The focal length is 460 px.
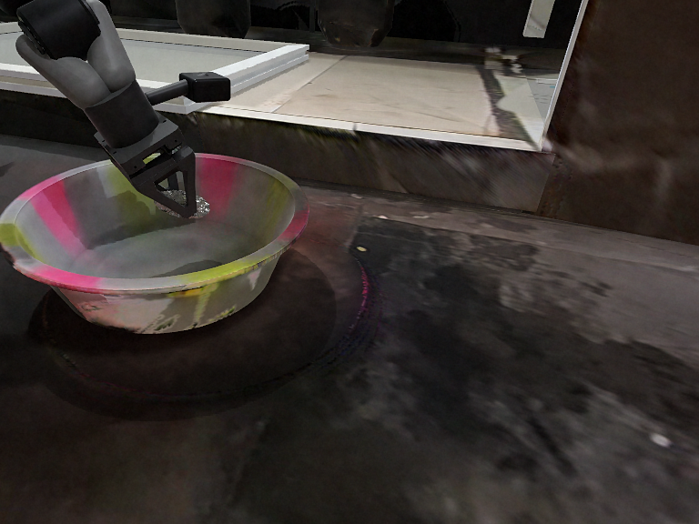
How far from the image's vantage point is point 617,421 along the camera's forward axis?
42.7 cm

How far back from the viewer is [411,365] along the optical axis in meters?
0.459

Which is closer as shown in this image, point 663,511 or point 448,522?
point 448,522

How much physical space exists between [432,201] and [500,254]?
0.568ft

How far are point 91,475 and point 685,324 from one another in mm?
618

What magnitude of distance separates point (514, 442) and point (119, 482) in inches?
12.27

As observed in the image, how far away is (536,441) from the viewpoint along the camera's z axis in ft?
1.310

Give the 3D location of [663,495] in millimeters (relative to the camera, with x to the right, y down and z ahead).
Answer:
(232, 175, 371)

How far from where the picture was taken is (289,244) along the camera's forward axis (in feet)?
1.452

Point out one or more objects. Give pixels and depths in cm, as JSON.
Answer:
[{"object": "pink yellow white basin", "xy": [75, 240], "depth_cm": 52.5}]

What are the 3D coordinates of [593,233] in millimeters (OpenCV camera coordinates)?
(364, -43, 736)

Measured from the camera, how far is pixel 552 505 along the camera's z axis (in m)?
0.353

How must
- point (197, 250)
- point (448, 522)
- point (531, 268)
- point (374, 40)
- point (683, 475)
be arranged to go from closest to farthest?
point (448, 522)
point (683, 475)
point (197, 250)
point (531, 268)
point (374, 40)

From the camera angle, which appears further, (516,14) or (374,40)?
(516,14)

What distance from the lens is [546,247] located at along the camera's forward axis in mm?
685

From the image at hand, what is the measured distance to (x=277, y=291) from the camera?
1.768 ft

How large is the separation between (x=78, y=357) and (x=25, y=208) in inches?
6.79

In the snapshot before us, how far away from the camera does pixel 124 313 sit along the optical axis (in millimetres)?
403
